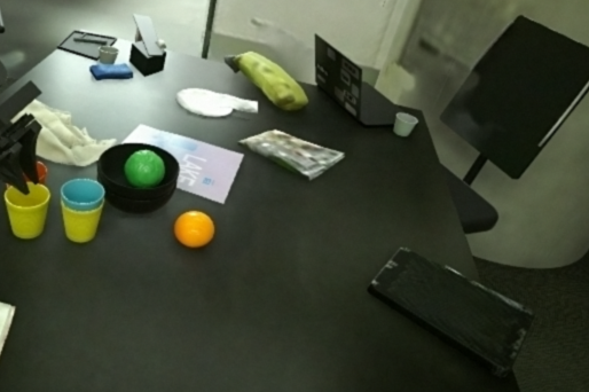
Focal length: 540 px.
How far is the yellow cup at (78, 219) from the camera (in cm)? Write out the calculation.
Actual size ≈ 6.1 cm
Opposite edges: (64, 219), (98, 220)
Size in the image = √((98 - 64)² + (220 - 219)²) = 34 px
Distance from the camera = focal length · actual size / size in the image = 540 · 6.1 / 34 = 96.9 cm
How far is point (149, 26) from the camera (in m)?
1.86
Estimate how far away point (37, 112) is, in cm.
124.9
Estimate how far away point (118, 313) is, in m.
0.90
